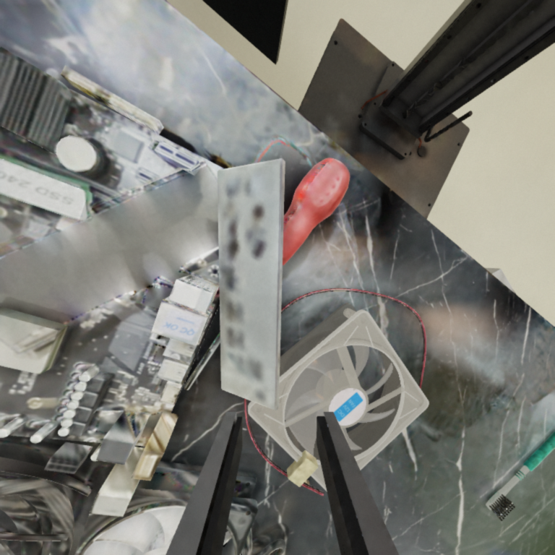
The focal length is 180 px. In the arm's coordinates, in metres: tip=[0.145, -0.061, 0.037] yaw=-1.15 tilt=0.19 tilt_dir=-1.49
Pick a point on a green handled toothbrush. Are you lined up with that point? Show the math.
Green handled toothbrush: pixel (497, 495)
Going straight down, the gripper lands at: (265, 358)
Error right in the picture ≈ 0.305 m
Error up in the picture ≈ -0.237 m
Picture right, in the arm's axes = (cos(yaw), sin(yaw)) = (cos(-1.15), sin(-1.15)) = (0.408, -0.913)
Picture up, in the arm's axes = (-sin(yaw), cos(yaw)) = (0.913, 0.408)
Move = error right * picture right + error up * picture up = 0.305 * (0.408, -0.913) + (-0.237) * (0.913, 0.408) = (-0.092, -0.375) m
Target = tip + move = (0.145, -0.061) + (-0.092, -0.375) = (0.053, -0.436) m
Length of the move = sqrt((-0.092)^2 + (-0.375)^2) = 0.386 m
Lined up (within 0.02 m)? 0.386 >= 0.02, so no
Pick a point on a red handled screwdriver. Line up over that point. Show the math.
Red handled screwdriver: pixel (331, 186)
Going straight down, the gripper lands at: (265, 358)
Error right in the picture ≈ 0.046 m
Error up in the picture ≈ 0.117 m
Picture right, in the arm's axes = (cos(yaw), sin(yaw)) = (cos(-1.15), sin(-1.15)) = (0.408, -0.913)
Picture up, in the arm's axes = (-sin(yaw), cos(yaw)) = (0.913, 0.408)
Move = error right * picture right + error up * picture up = 0.046 * (0.408, -0.913) + 0.117 * (0.913, 0.408) = (0.126, 0.006) m
Target = tip + move = (0.145, -0.061) + (0.126, 0.006) = (0.271, -0.055) m
Length of the move = sqrt(0.126^2 + 0.006^2) = 0.126 m
Lined up already (within 0.02 m)? 0.126 >= 0.02, so no
